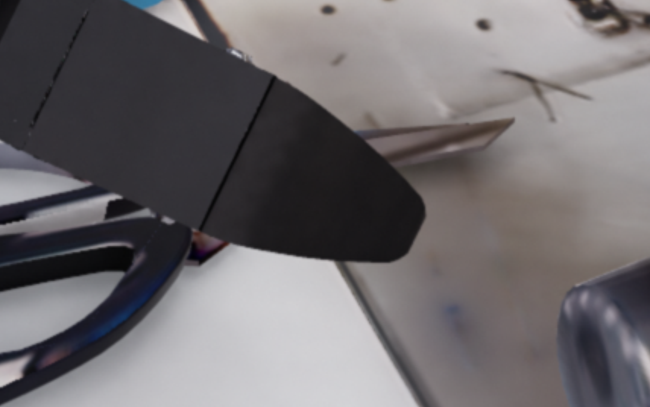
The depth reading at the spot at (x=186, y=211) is 10.4 inches.
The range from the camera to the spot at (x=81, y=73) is 10.1 inches.
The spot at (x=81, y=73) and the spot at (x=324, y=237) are 2.1 inches apart.
